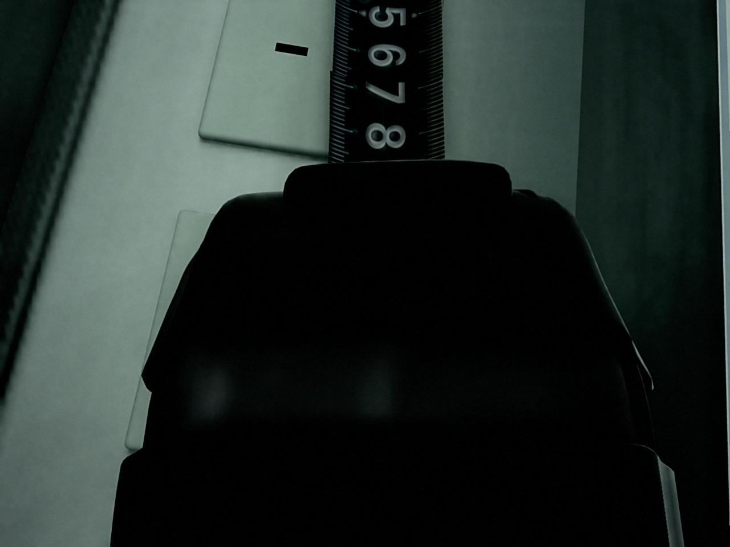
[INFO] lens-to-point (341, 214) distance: 0.071 meters.
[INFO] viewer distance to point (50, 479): 0.141 meters.
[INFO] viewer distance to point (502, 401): 0.059 meters.
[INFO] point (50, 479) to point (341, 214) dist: 0.098 meters.
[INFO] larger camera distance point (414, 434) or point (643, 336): Point (643, 336).
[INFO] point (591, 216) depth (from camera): 0.157 meters.
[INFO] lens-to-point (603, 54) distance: 0.165 meters.
